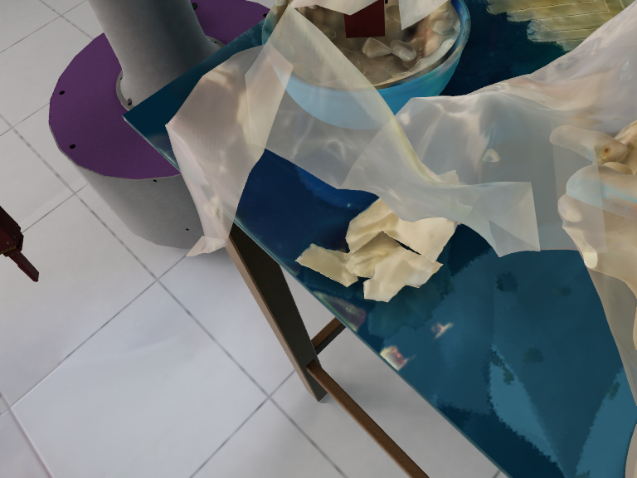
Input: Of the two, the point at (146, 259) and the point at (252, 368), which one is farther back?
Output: point at (146, 259)
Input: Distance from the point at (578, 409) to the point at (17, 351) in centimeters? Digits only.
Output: 122.1
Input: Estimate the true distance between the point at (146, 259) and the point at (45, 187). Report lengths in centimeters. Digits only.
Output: 43.0
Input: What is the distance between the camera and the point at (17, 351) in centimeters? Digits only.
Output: 112.2
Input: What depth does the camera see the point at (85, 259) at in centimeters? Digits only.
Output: 123.2
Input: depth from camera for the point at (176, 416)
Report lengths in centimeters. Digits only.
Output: 99.7
